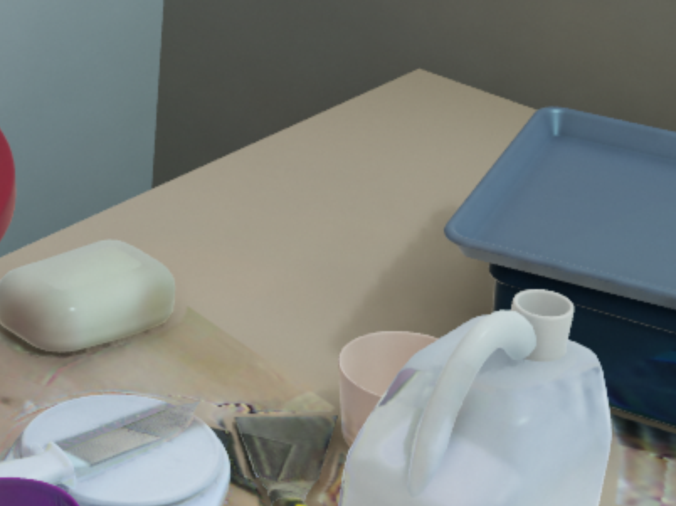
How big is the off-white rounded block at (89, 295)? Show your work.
Physical span ≈ 14.7 cm
Endpoints: (1, 325), (169, 270)
Apparent span = √((169 − 1)² + (325 − 270)²) = 177 px
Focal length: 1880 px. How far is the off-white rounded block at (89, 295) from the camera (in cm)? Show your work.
Distance from the camera = focal length × physical span ÷ apparent span = 1880 × 14.7 ÷ 177 = 156.1 cm
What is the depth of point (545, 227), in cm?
149.4
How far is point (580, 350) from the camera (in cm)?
113.6
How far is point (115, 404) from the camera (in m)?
1.399
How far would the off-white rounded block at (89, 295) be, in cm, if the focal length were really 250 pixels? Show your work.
Distance from the camera = focal length × physical span ÷ apparent span = 250 × 14.7 ÷ 177 = 20.8 cm
